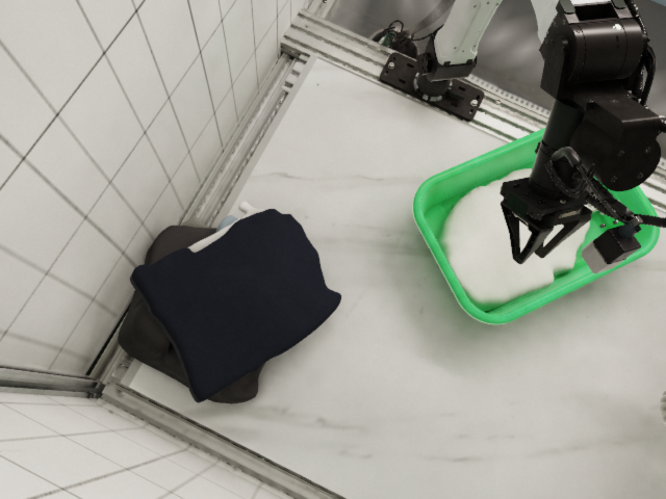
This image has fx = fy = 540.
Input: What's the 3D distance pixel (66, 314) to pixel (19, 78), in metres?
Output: 0.394 m
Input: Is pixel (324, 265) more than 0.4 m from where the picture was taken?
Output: yep
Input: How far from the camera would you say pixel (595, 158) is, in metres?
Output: 0.504 m
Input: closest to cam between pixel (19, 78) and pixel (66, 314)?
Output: pixel (19, 78)
